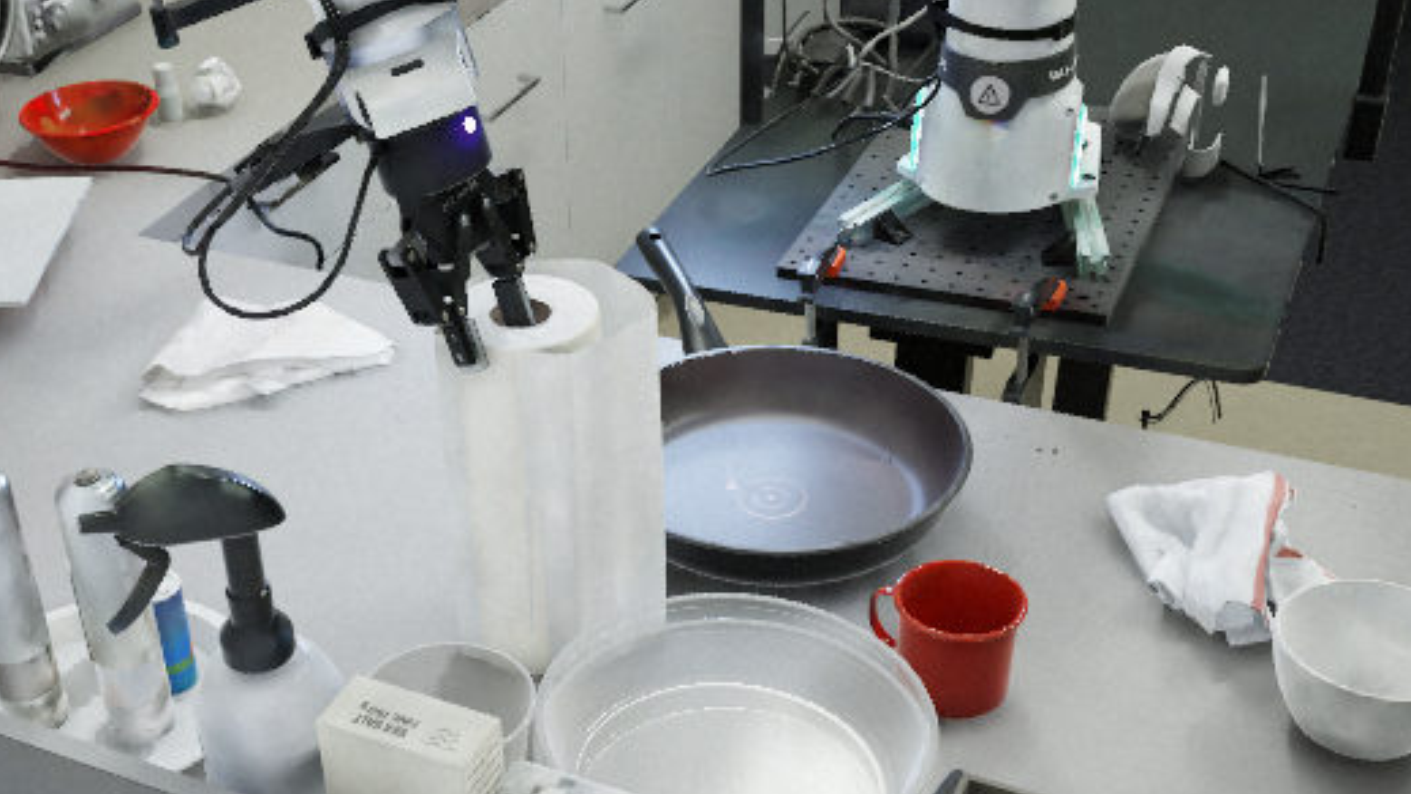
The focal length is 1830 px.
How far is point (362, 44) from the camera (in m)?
1.095
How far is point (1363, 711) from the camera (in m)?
1.177
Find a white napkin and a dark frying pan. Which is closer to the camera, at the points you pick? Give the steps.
White napkin: pixel (213, 352), depth: about 175.0 cm
Dark frying pan: pixel (795, 469), depth: about 155.3 cm
Compare the depths: 155.3 < 175.0
Answer: dark frying pan
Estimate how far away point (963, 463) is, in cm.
144.3
